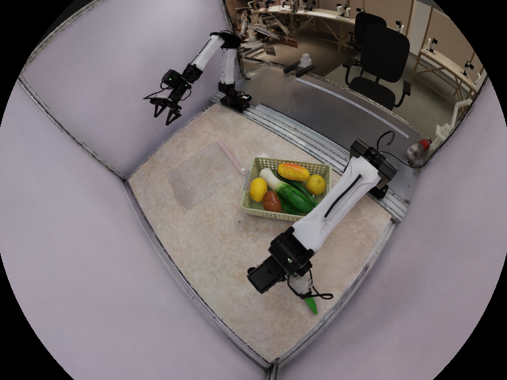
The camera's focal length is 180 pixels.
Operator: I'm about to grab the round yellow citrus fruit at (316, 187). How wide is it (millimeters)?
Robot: 72
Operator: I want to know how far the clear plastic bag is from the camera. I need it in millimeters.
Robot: 728
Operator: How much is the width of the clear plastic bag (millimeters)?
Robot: 310
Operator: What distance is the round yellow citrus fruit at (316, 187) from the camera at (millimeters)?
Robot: 599
